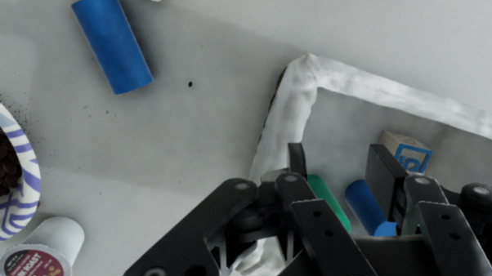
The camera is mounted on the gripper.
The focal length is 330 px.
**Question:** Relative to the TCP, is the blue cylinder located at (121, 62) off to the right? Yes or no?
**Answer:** no

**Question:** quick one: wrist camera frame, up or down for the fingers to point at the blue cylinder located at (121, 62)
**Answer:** up

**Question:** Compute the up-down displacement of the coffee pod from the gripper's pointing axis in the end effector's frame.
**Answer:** 3.6 inches down

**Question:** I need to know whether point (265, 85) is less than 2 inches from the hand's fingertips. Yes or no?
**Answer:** no

